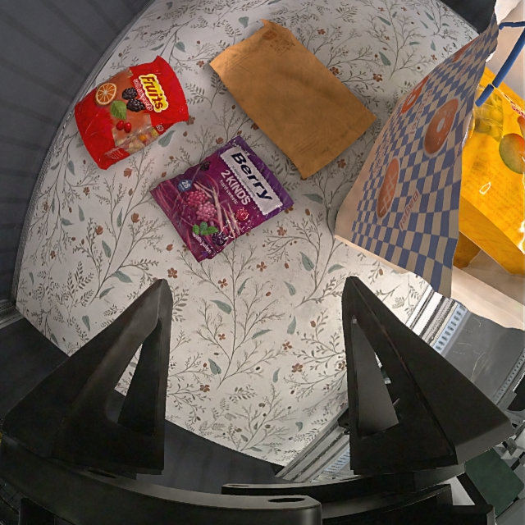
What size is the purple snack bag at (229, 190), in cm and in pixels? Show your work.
Actual span ≈ 15.5 cm
Endpoints: (174, 228), (267, 166)
Span in the image = √((267 - 174)² + (228 - 166)²) = 112 px
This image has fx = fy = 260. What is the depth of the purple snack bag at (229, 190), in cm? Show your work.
Distance = focal length × actual span / span in the image = 260 × 15.5 / 112 = 36.0 cm
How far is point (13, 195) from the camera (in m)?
0.329
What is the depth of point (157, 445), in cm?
7.6
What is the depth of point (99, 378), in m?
0.051
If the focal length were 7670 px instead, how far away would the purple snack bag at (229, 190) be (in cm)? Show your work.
Distance = focal length × actual span / span in the image = 7670 × 15.5 / 112 = 1061.5 cm
